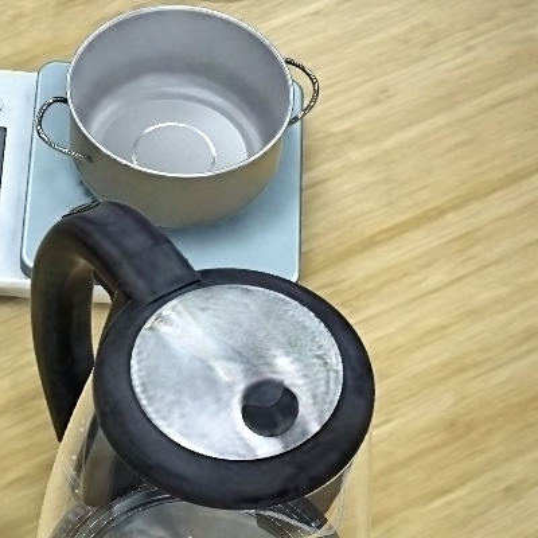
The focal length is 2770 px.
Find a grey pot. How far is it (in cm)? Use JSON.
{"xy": [135, 105], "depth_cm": 152.7}
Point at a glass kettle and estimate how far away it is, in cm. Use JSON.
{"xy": [236, 378], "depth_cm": 116.1}
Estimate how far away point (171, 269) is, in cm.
120.2
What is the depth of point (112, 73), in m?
1.521
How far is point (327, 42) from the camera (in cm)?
160.2
